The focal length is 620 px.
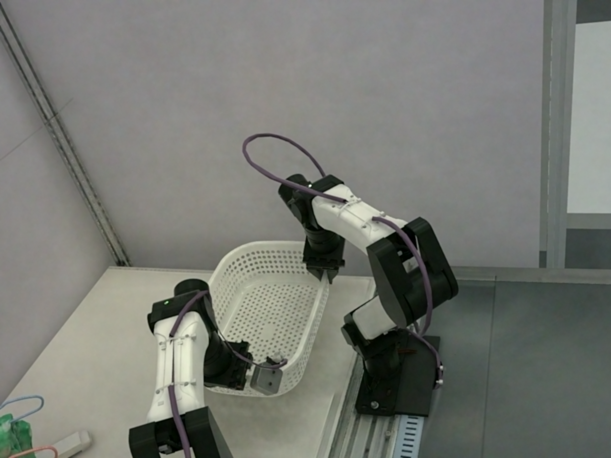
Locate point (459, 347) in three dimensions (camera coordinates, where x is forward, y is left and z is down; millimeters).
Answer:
(1166, -291, 222)

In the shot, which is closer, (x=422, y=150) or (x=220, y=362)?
(x=220, y=362)

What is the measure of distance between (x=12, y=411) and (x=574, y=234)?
6.849ft

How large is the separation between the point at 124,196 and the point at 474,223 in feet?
2.735

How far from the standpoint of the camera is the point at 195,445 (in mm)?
664

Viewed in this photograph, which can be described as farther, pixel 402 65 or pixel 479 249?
pixel 479 249

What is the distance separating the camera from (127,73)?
4.221 ft

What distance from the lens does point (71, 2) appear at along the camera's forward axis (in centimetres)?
121.7

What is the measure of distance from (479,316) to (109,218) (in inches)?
36.75

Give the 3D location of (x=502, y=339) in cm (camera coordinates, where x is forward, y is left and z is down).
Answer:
(115.7, -36.9, 20.7)

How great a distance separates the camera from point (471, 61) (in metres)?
1.065

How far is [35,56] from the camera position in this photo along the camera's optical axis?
52.23 inches

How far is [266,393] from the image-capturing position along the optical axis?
972 millimetres

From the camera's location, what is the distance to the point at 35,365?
1381 mm

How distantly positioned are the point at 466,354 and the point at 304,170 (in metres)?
0.495

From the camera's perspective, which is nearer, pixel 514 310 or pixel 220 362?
pixel 220 362

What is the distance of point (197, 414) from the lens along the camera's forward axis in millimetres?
671
